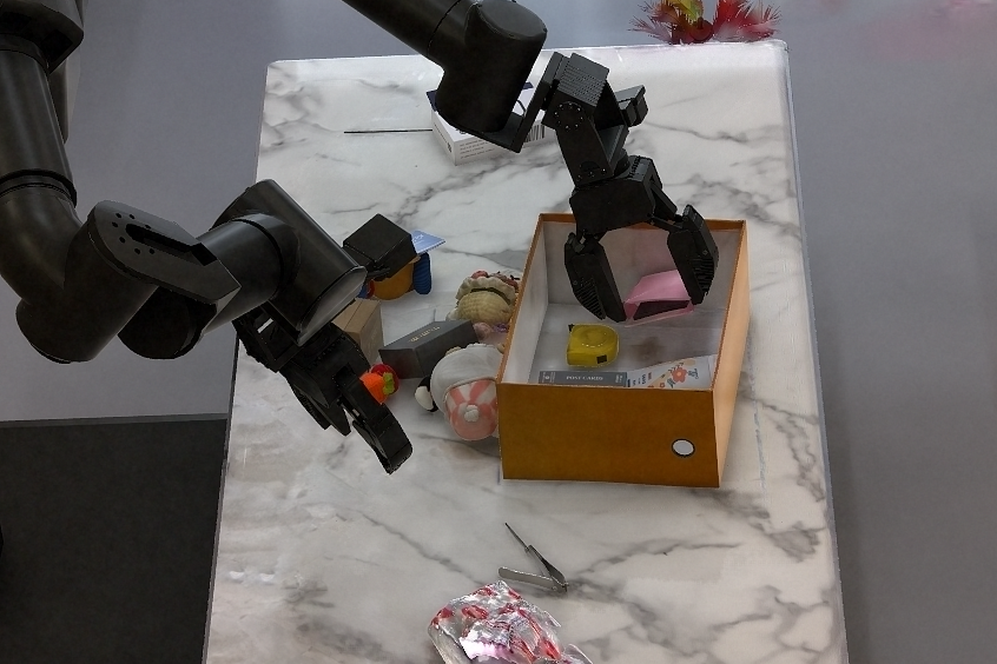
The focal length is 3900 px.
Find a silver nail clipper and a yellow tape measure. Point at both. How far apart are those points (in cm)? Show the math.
Silver nail clipper: at (553, 585), depth ≈ 363.8 cm
Yellow tape measure: at (599, 340), depth ≈ 392.1 cm
Gap in the image plane ≈ 23.3 cm
Depth gap = 392.1 - 363.8 = 28.3 cm
Distance = √(gap in the image plane² + depth gap²) = √(23.3² + 28.3²) = 36.7 cm
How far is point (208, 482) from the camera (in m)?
4.030
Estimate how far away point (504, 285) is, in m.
3.915
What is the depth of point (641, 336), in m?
3.958
